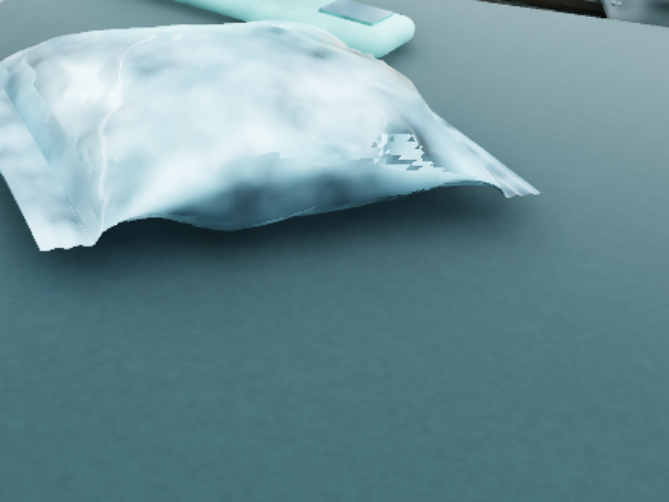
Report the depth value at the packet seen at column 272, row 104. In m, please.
0.266 metres
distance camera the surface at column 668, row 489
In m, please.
0.213 metres
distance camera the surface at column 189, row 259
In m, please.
0.264 metres
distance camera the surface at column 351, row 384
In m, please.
0.229 metres
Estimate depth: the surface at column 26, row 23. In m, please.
0.398 metres
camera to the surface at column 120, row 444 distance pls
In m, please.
0.201 metres
